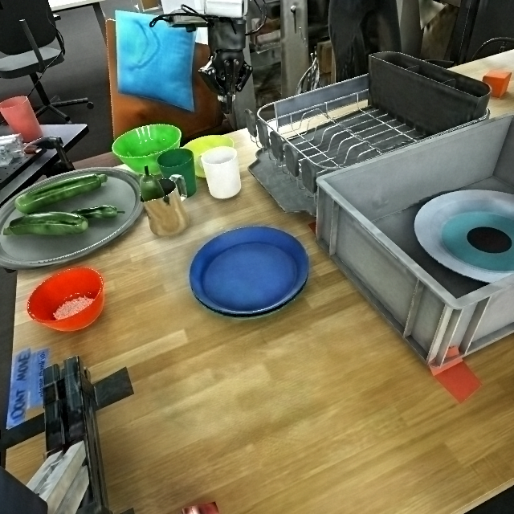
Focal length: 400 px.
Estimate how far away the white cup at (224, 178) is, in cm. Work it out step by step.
Physical size ~ 10.4 cm
Opposite edges: (214, 147), (230, 196)
Apparent size = sqrt((230 - 214)**2 + (196 - 147)**2) = 52 px
Distance from the camera = focal length * physical size / apparent size = 400 * 10.4 / 52 = 80.0 cm
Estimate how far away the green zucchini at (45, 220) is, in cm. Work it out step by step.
Physical size ~ 4.3 cm
Opposite edges: (45, 212), (45, 234)
Apparent size = 234 - 212 = 22 px
Distance from the camera = focal length * physical size / apparent size = 400 * 4.3 / 22 = 78.2 cm
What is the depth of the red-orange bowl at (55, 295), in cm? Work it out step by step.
Physical size ~ 10.9 cm
Opposite edges: (28, 299), (103, 299)
Apparent size = 103 - 28 = 75 px
Distance from the camera = focal length * physical size / apparent size = 400 * 10.9 / 75 = 58.1 cm
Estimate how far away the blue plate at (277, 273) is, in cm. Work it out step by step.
Physical size ~ 18.8 cm
Opposite edges: (189, 270), (309, 270)
Apparent size = 309 - 189 = 120 px
Distance from the camera = focal length * physical size / apparent size = 400 * 18.8 / 120 = 62.7 cm
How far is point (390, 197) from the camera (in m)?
0.683
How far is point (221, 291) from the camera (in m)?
0.612
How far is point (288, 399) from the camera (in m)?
0.482
